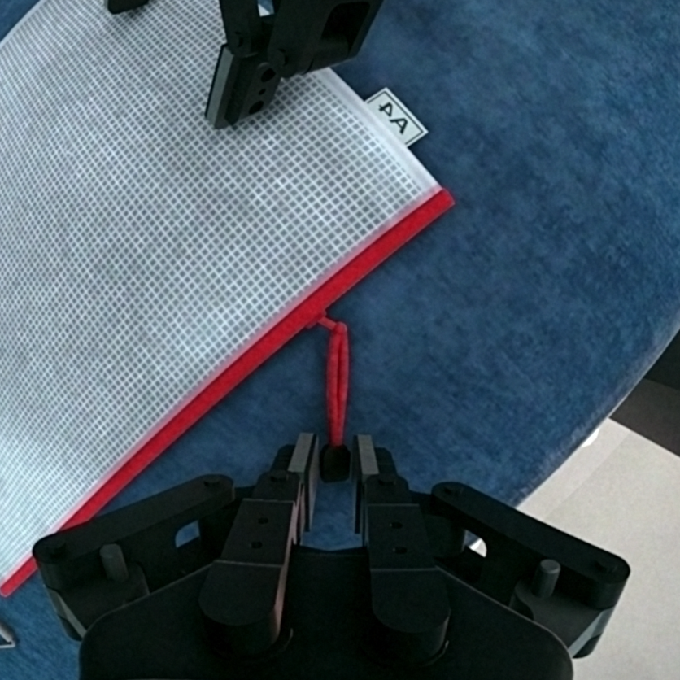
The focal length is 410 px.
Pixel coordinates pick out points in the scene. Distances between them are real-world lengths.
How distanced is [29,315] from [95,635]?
0.160 m

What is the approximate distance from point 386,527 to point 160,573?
0.185 feet

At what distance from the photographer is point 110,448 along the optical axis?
0.156 meters

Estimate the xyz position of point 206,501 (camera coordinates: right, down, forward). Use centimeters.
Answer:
(-3.4, 4.1, 9.4)

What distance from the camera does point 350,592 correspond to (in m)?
0.065

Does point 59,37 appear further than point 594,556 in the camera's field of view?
Yes

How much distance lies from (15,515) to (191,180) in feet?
0.676

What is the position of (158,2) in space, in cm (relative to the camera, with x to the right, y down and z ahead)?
(-8.8, -15.8, 13.1)

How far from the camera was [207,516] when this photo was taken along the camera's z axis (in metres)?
0.099

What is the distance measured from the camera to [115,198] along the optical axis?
0.144 m

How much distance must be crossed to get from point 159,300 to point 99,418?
61 mm

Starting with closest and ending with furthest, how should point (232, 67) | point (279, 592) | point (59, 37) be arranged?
point (279, 592) → point (232, 67) → point (59, 37)

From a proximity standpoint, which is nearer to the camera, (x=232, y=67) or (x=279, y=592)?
(x=279, y=592)

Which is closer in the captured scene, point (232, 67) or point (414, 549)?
point (414, 549)

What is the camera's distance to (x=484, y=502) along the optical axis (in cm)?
9.6

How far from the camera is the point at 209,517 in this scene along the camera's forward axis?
0.099m

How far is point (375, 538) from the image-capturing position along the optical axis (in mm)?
74

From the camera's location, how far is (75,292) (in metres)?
0.149

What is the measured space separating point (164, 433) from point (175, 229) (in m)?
0.081

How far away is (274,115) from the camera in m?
0.139

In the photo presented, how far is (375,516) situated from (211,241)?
0.113 m

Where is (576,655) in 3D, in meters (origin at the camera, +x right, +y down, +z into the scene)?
(0.052, 0.071, 0.060)

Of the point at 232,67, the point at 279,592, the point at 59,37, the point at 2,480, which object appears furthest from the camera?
the point at 2,480
